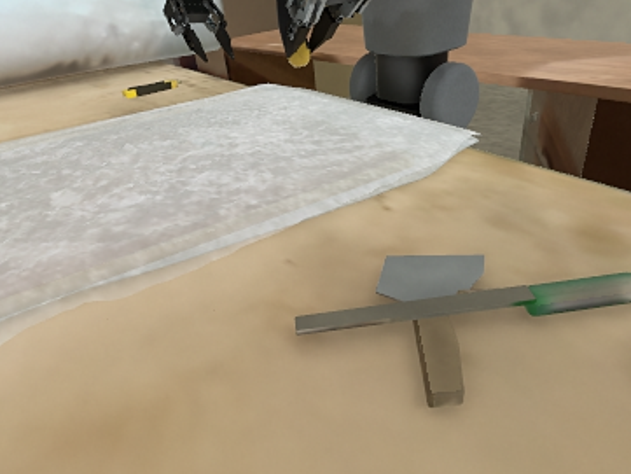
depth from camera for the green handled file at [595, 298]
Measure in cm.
38.0

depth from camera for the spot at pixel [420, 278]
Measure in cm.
43.0

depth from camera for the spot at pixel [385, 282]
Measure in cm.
43.1

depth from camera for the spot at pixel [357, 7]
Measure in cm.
49.0

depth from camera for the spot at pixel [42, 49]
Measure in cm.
137.8

